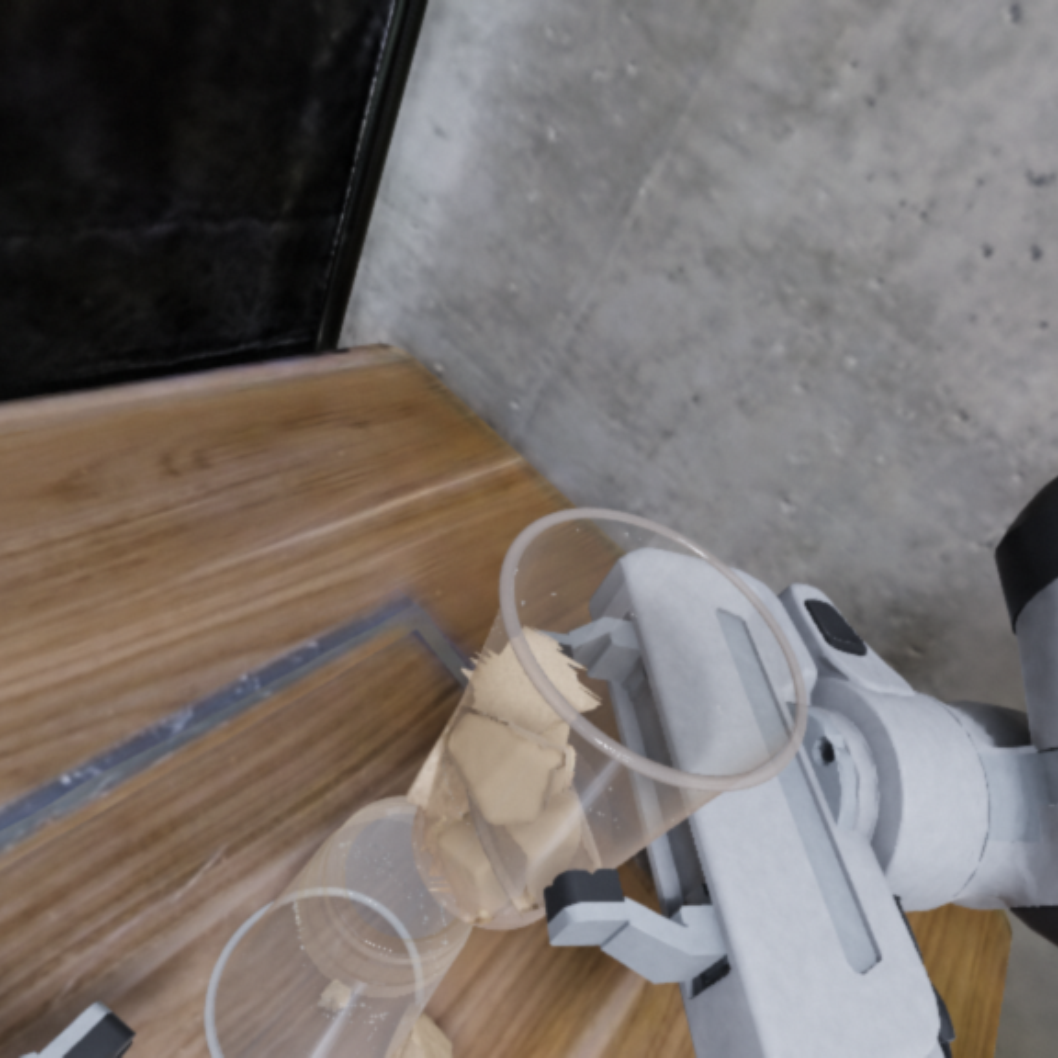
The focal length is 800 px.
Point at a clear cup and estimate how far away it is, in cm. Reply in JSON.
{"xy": [607, 799], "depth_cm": 19.9}
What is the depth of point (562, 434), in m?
0.721
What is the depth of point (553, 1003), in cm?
41.3
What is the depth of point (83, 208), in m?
0.499
